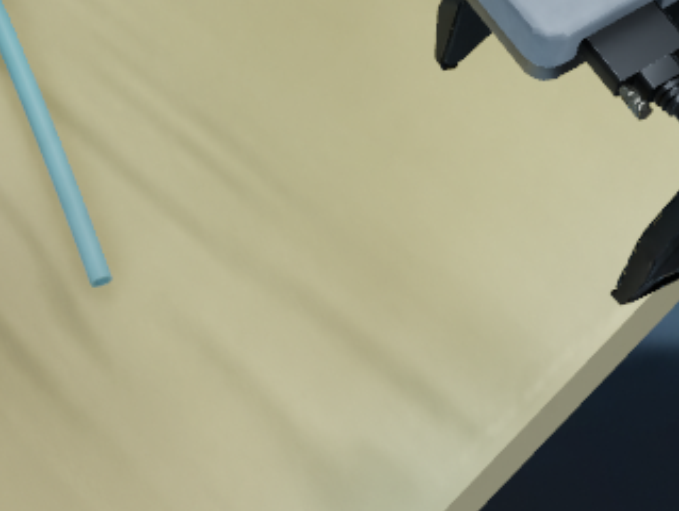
Would the spot at (671,50) be more than 10 inches from the camera in this shot? Yes or no? -> yes
I wonder if the spot at (92,284) is further away from the camera than the spot at (571,28). Yes or no? -> yes
depth of the spot at (584,5)
(Unit: inches) Round it. Just the number. -> 30
Order the spot at (39,141) and the spot at (497,11) by distance to the camera: which is closest? -> spot at (497,11)
How far off is the spot at (35,118) from whoever took this picture (inches)? Round it. Just the number. -> 40
